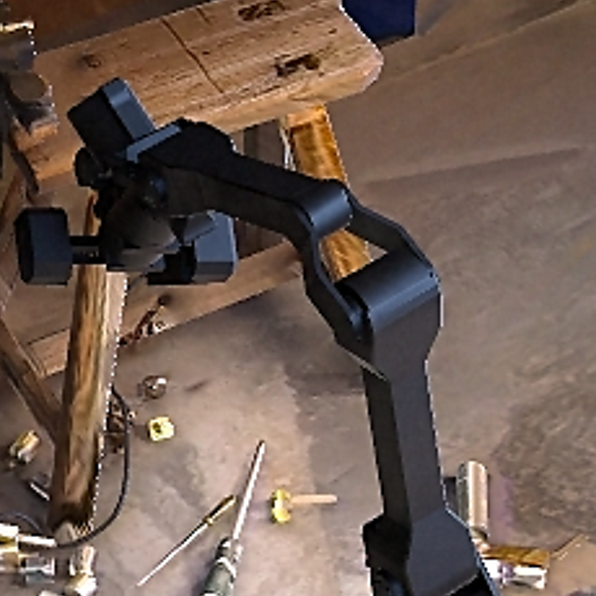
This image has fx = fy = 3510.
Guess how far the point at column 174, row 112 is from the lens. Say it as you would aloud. Three hundred thirty-four centimetres
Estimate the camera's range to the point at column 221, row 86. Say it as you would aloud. Three hundred thirty-six centimetres
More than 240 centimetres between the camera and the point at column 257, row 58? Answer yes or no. Yes
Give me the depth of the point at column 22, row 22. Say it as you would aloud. Three hundred twenty-eight centimetres
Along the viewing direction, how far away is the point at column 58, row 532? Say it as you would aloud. Three hundred fifty-one centimetres
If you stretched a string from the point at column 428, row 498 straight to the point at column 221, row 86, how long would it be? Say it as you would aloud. Seventy-five centimetres
